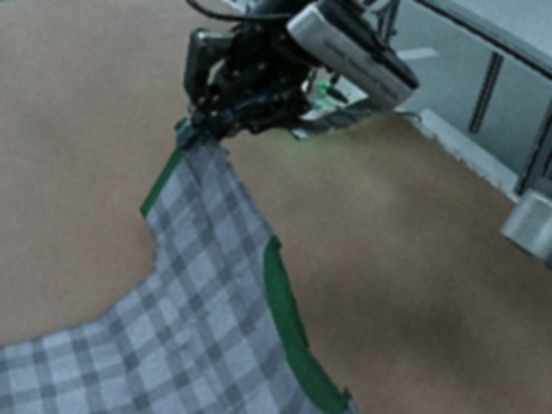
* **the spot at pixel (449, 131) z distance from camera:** 90 inches.
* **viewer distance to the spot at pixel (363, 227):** 29 inches.
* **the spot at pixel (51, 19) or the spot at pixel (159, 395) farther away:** The spot at pixel (51, 19).
